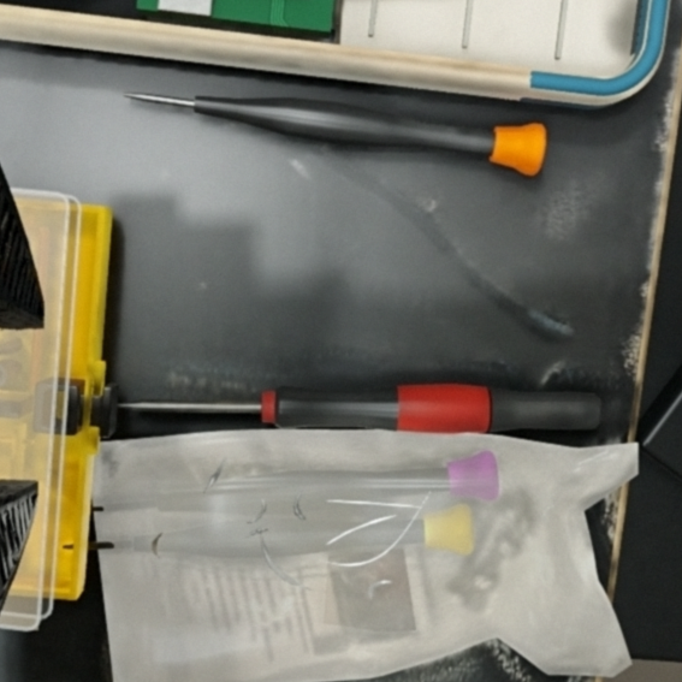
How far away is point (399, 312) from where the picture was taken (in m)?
0.282

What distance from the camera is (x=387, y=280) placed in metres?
0.281

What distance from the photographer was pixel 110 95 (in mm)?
275

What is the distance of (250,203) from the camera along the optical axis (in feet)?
0.913

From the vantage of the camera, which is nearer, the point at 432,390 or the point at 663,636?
the point at 432,390

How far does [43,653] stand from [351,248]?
0.151m

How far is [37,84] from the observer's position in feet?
0.899

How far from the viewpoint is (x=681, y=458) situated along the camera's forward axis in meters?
0.749

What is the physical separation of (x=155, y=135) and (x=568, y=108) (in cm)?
11.9

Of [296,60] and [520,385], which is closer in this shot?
[296,60]

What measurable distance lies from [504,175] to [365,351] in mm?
65

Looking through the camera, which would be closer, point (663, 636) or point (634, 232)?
point (634, 232)

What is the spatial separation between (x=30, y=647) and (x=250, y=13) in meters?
0.192

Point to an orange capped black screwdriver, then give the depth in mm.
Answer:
(350, 120), 267 mm

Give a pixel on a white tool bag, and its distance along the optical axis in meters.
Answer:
[200, 605], 0.279 meters

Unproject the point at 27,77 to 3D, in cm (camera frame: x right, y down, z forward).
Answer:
(-8.9, -7.4, 27.4)

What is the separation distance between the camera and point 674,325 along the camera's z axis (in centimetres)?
77.2

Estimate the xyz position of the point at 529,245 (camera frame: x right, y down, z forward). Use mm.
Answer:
(55, -28, 282)

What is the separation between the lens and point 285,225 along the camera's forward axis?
279mm
